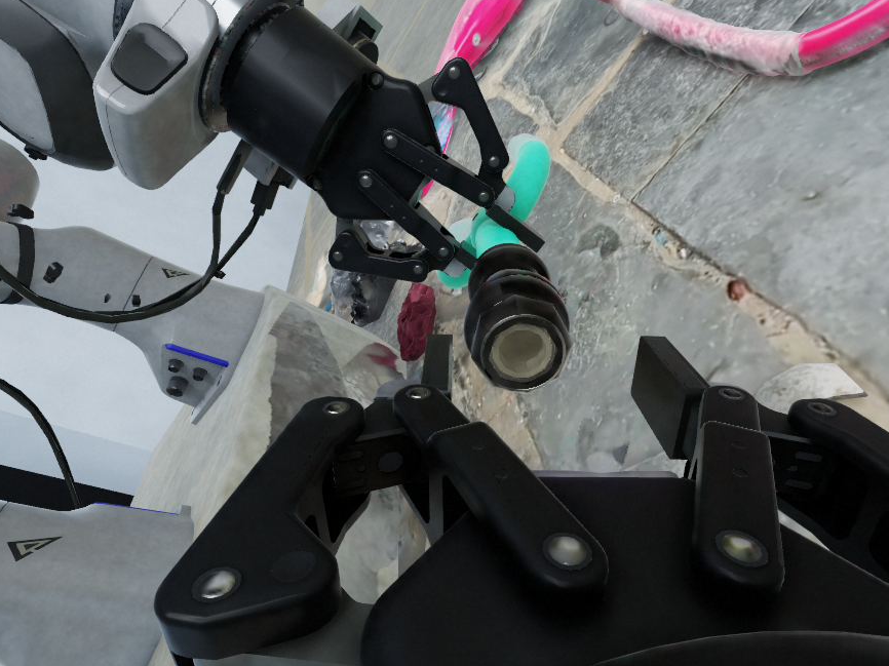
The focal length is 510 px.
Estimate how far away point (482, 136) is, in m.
0.27
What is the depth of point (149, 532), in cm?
45.7
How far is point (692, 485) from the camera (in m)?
0.10
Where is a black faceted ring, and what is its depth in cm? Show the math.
Position in the image: (494, 320)
Edge pixels: (478, 369), (562, 322)
Size in the image = sqrt((562 - 478)**2 + (369 - 322)**2) = 96 px
Real size ~ 3.2 cm
Depth = focal length * real size / size in the image = 510 * 3.2 / 96 = 17.0 cm
